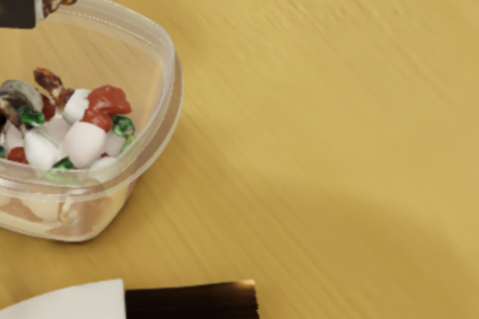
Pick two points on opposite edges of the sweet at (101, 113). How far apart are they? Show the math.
True size ≈ 4.4 cm
Opposite edges: (70, 159), (120, 87)
Apparent size = √((120 − 70)² + (159 − 87)²) = 88 px
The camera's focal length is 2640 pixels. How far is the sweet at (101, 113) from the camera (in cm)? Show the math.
Distance from the camera = focal length × true size / apparent size = 2640 × 4.4 / 88 = 132.0 cm
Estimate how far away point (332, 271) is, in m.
1.239
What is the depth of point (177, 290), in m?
1.200
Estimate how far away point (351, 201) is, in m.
1.266
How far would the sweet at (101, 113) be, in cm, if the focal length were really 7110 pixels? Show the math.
Distance from the camera = focal length × true size / apparent size = 7110 × 4.4 / 88 = 355.5 cm
